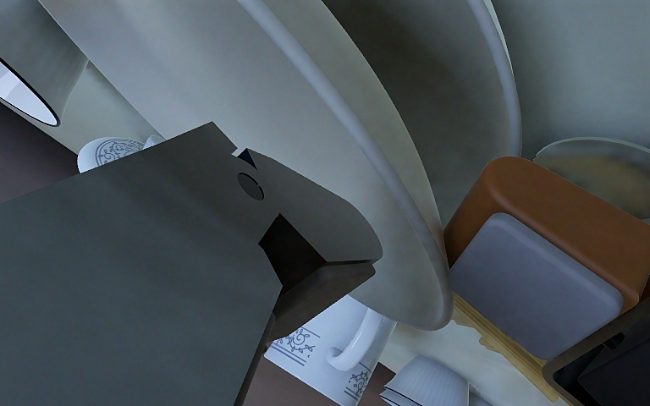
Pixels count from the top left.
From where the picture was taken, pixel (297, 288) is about 7.2 centimeters away.
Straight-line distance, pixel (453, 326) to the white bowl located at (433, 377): 18.7 centimeters.
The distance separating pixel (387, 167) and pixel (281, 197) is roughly 1.8 centimeters.
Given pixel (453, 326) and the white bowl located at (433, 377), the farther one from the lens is the white bowl located at (433, 377).
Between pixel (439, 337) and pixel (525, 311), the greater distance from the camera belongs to pixel (439, 337).
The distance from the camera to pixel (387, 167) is 6.7 centimeters.
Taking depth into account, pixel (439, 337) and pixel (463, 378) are 14.5 centimeters apart.
